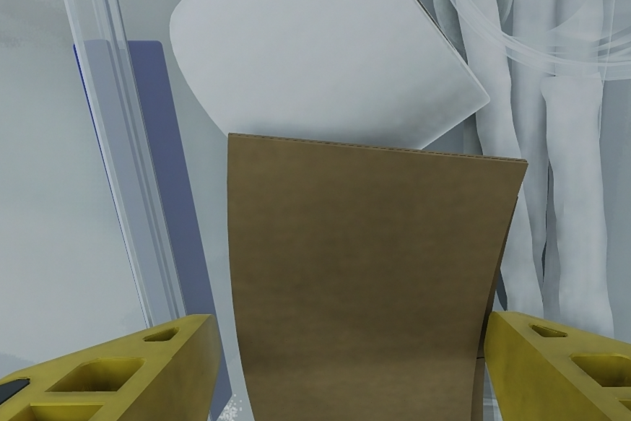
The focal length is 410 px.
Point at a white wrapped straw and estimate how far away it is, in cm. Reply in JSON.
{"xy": [573, 133], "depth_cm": 10.0}
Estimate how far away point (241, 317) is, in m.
0.090
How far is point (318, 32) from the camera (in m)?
0.068
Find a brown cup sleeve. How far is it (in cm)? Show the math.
Position in the image: (312, 283)
Edge pixels: (231, 291), (484, 314)
Span in the image = √((484 - 231)² + (314 - 291)²) = 254 px
Physical span ≈ 5.7 cm
Distance = focal length · physical span / span in the image = 410 · 5.7 / 254 = 9.2 cm
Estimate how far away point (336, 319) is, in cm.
9.2
